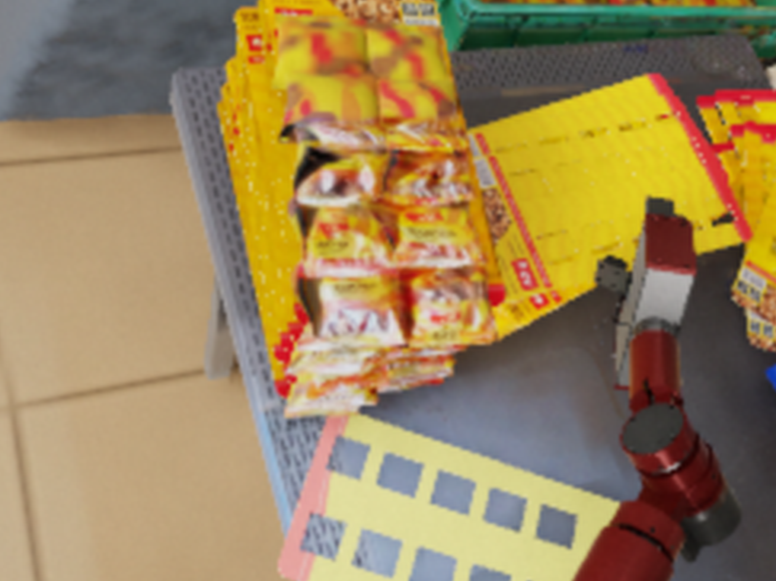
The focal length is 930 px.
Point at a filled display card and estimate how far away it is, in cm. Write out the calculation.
Position in the image: (384, 199)
Edge pixels: (290, 171), (471, 153)
Size in the image = sqrt((471 - 290)**2 + (171 - 153)**2) = 182 px
Actual size ~ 15.4 cm
Depth = focal length * actual size / size in the image = 930 * 15.4 / 182 = 78.7 cm
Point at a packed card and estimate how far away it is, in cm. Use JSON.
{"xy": [295, 333], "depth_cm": 77.9}
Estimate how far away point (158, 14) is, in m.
1.559
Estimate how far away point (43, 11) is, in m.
1.505
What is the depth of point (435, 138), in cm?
79.0
